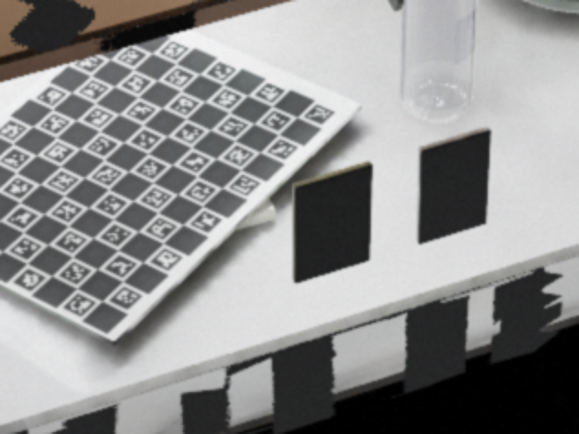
**Is the water bottle at 426,75 at less than 1.2 meters from the camera?
Options: Yes | No**
No

**Can you tell how far the checkerboard calibration board at 187,155 is from the camera?
Options: 2.74 meters | 1.35 meters | 0.66 meters**
2.74 meters

**Where along the depth axis is pixel 19,369, counting from the camera?
Options: 5.55 meters | 2.58 meters | 11.93 meters | 1.20 meters**
2.58 meters

**How much distance separates the camera from pixel 559,267?
Options: 2.55 meters | 5.11 meters**
2.55 meters

